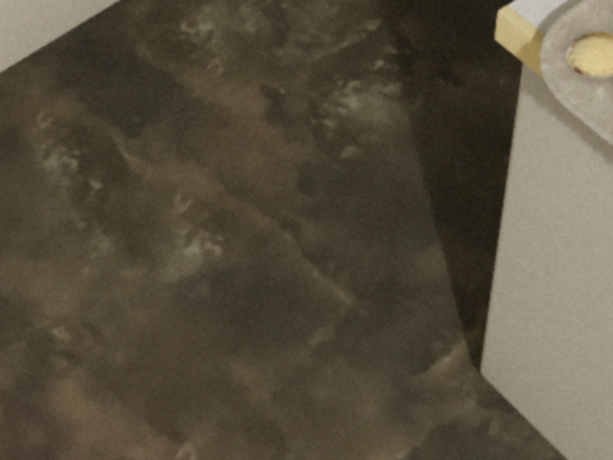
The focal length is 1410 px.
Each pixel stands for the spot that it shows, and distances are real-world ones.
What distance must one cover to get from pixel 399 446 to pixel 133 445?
14.77 inches

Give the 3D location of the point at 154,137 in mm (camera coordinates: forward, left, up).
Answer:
(2294, 249, 152)

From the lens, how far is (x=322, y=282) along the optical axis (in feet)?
7.00

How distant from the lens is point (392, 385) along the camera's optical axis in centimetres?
203.7

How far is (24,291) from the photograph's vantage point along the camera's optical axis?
2142mm

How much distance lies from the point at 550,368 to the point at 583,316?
0.17 metres

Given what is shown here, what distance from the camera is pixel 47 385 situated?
6.738 ft

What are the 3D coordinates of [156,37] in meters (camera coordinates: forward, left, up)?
(2.411, 0.260, 0.333)

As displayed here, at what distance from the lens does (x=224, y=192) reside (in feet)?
7.31

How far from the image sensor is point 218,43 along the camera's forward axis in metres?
2.40

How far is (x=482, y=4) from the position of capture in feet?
7.95

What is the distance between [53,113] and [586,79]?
4.047 feet

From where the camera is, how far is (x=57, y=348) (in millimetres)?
2087

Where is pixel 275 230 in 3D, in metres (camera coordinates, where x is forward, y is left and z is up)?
(2.187, 0.048, 0.000)

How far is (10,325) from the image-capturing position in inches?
83.08
